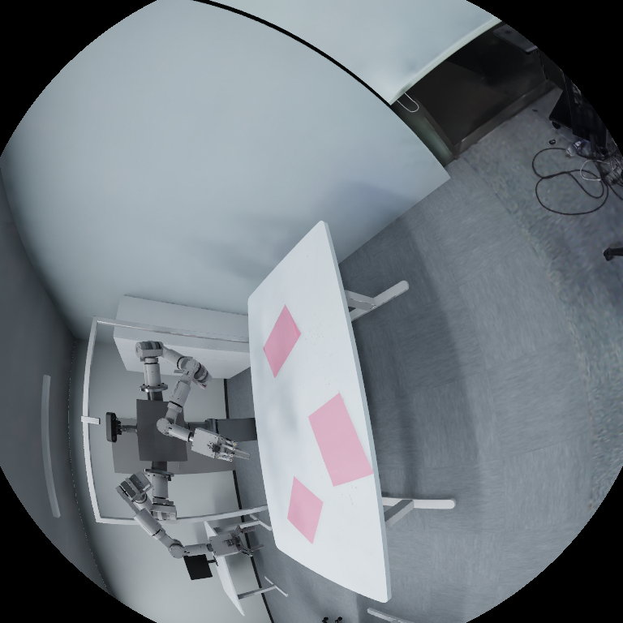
Give an estimate of the distance between point (394,337) and the pink paper sheet at (274,354). Roughly 0.82 m.
The pink paper sheet at (274,354) and point (380,238): which one is nearer to the camera? The pink paper sheet at (274,354).
How far is point (248,420) from point (261,265)? Roughly 1.23 m.
